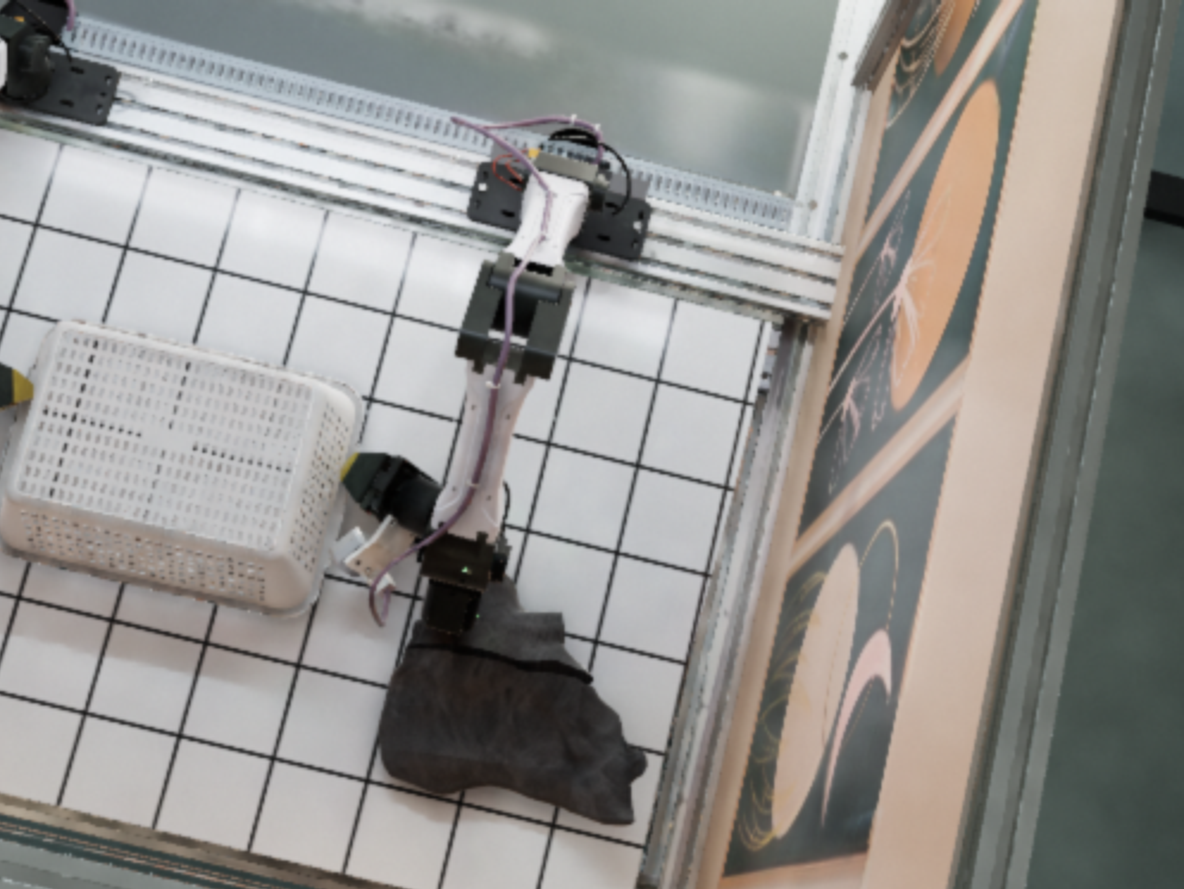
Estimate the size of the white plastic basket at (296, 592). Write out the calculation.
Actual size: about 35.9 cm
Edges: (9, 428), (345, 508)
Size in pixels = sqrt((345 - 9)^2 + (508 - 428)^2) = 345 px
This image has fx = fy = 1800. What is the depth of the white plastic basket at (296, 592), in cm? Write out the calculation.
Distance from the camera = focal length * actual size / size in pixels = 1800 * 35.9 / 345 = 187.3 cm
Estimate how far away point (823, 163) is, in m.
2.057
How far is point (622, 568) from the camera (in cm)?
194.2
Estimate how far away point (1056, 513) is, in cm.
101.7
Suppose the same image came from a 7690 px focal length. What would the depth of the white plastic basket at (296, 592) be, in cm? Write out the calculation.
Distance from the camera = focal length * actual size / size in pixels = 7690 * 35.9 / 345 = 800.2 cm
